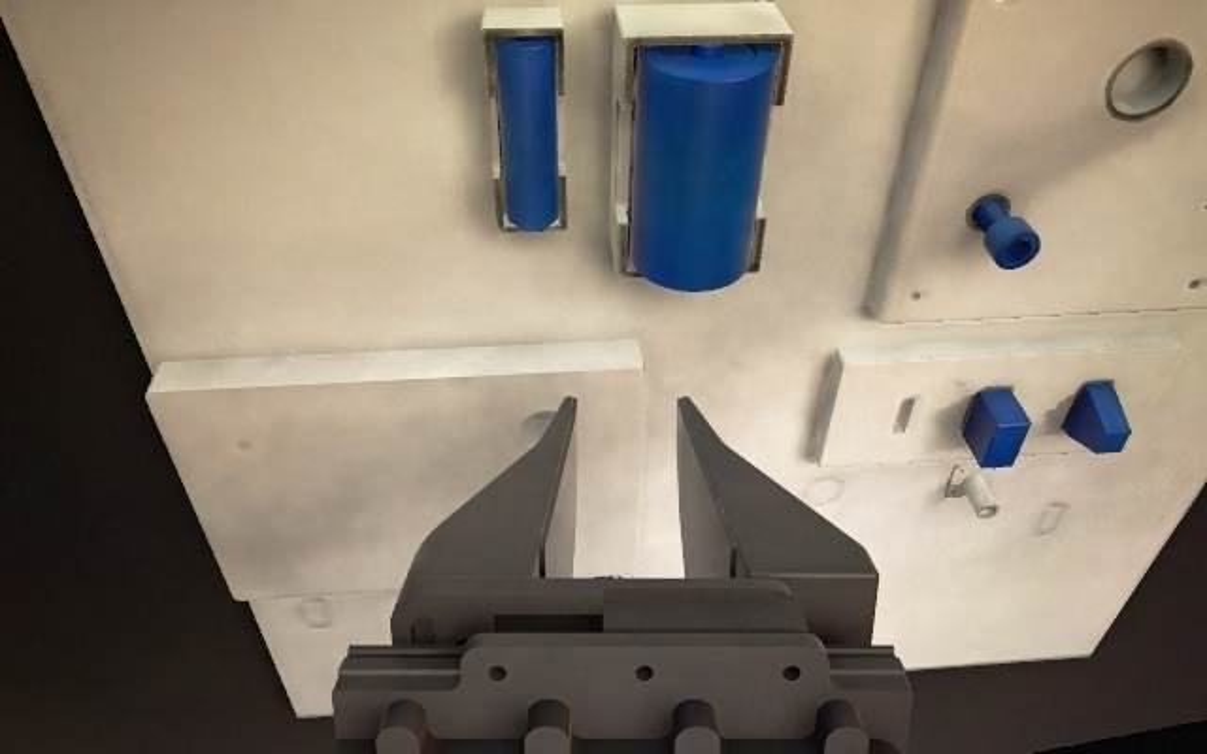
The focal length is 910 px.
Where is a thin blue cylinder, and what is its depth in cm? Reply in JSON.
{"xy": [529, 72], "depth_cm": 21.4}
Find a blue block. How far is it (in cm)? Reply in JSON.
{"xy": [1094, 406], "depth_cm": 30.4}
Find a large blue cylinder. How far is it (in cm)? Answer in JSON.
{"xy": [713, 91], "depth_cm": 20.2}
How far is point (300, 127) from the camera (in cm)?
23.3
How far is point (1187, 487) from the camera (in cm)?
36.6
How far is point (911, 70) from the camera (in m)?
0.238
